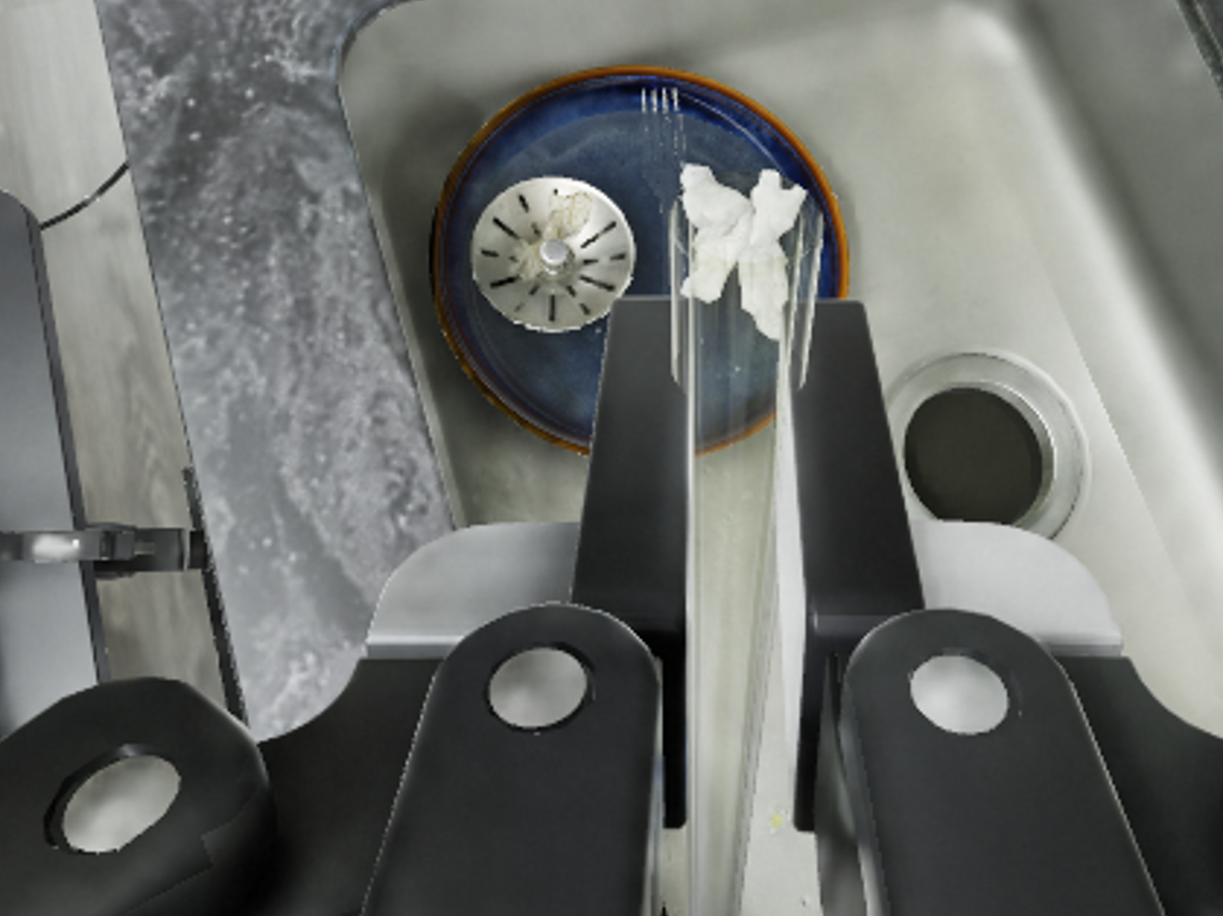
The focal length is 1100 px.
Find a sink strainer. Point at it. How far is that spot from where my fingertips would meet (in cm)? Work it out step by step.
Where the fingertips would meet: pixel (732, 396), depth ≈ 10.0 cm
Sink strainer: pixel (564, 226), depth ≈ 57.7 cm
Forward = object depth - fingertip depth = 57.7 - 10.0 = 47.7 cm
Right of the fingertips ≈ -7.7 cm
Down from the fingertips ≈ -4.9 cm
Straight-line distance = √(forward² + right² + down²) = √(47.7² + (-7.7)² + (-4.9)²) = 48.6 cm
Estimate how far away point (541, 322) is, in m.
0.551
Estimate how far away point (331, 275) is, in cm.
44.0
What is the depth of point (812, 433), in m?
0.077
